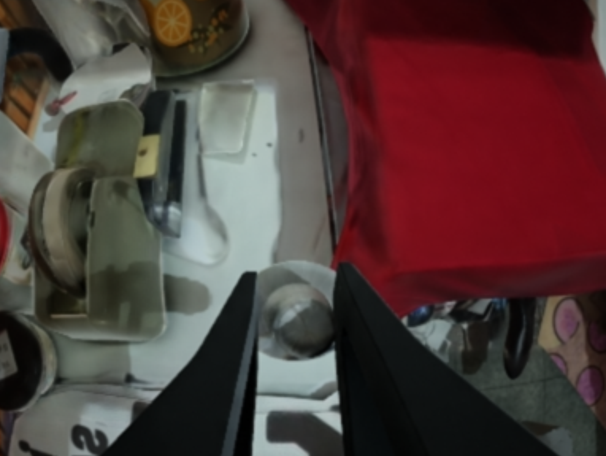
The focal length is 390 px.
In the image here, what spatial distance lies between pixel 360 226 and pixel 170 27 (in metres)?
0.254

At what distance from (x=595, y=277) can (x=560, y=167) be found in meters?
0.138

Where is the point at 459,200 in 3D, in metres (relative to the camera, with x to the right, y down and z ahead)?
(0.095, -0.015, 0.222)

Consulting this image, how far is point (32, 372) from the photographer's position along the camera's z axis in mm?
228

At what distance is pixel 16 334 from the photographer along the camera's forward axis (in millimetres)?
237

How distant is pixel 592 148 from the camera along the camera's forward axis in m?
0.234

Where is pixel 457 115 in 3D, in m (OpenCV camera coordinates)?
(0.106, -0.075, 0.240)

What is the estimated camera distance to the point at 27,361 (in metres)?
0.231

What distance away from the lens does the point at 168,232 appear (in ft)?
0.979

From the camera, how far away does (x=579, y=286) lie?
0.301 metres

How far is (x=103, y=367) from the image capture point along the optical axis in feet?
0.896

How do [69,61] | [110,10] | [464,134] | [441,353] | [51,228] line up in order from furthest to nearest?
[441,353] → [69,61] → [110,10] → [464,134] → [51,228]

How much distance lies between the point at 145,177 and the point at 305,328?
9.05 inches

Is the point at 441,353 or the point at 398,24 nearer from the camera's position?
the point at 398,24

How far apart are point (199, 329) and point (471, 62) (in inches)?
11.54

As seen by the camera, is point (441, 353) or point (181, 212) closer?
point (181, 212)

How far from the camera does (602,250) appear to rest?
0.213 m
